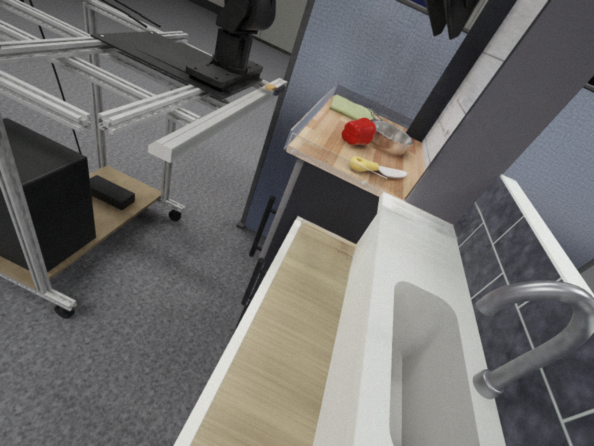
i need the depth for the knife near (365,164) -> Approximately 47.4 centimeters.
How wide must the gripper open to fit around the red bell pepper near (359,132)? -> Approximately 6.2 centimeters.
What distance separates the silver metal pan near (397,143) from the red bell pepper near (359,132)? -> Approximately 9.5 centimeters.
